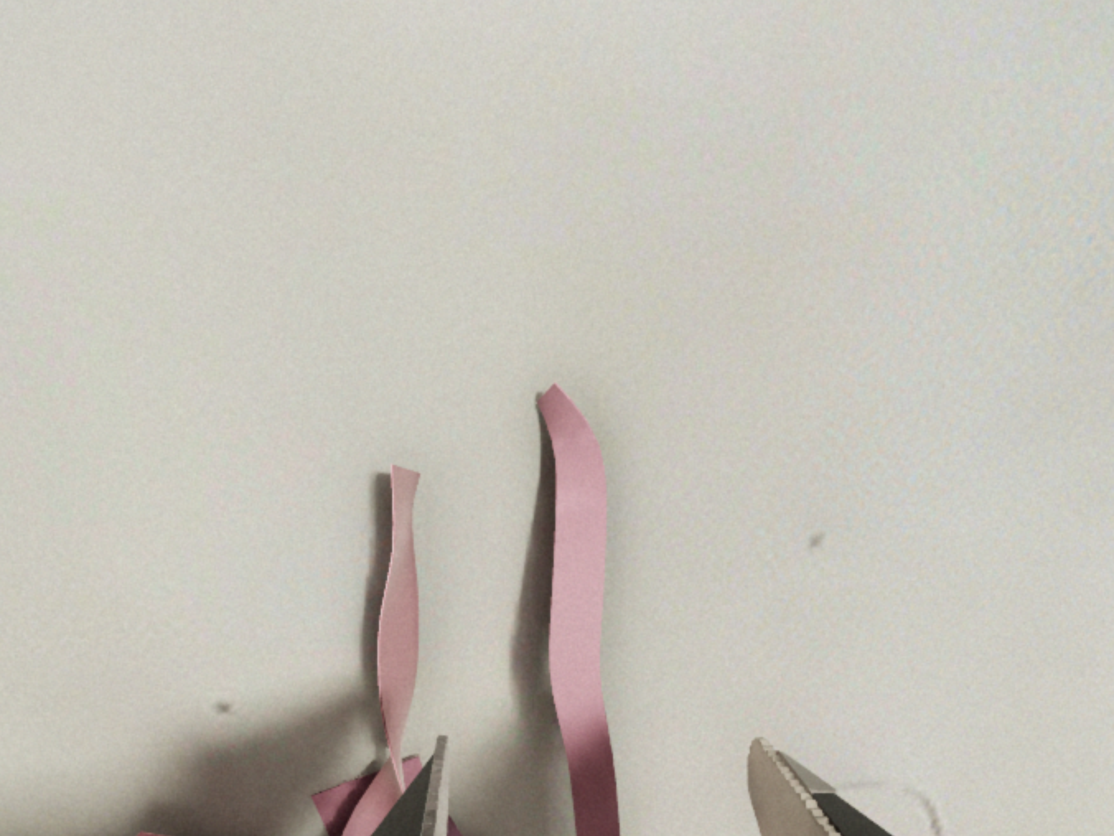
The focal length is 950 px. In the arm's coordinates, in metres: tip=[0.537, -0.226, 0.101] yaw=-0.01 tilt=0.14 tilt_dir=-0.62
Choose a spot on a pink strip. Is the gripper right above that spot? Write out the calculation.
Pink strip: pixel (572, 650)
Spot straight below the gripper: (532, 557)
Error right in the picture: about 0.002 m
Error up in the picture: about -0.004 m
Picture right, in the arm's axes = (cos(yaw), sin(yaw)) = (cos(-0.01), sin(-0.01)) = (1.000, -0.010)
Picture up, in the arm's axes = (-sin(yaw), cos(yaw)) = (0.010, 1.000)
Move = error right * picture right + error up * picture up = 0.002 * (1.000, -0.010) + (-0.004) * (0.010, 1.000) = (0.002, -0.004) m
Target = tip + move = (0.537, -0.226) + (0.002, -0.004) = (0.539, -0.230) m
Length of the move = sqrt(0.002^2 + (-0.004)^2) = 0.004 m
Lined up (within 0.02 m)? 0.004 < 0.02, so yes
